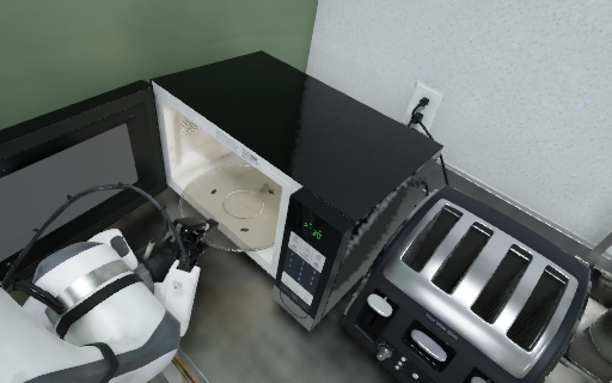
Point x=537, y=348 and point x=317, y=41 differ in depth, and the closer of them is point x=537, y=348.
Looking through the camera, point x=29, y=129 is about 51 cm away.
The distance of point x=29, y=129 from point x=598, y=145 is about 99 cm.
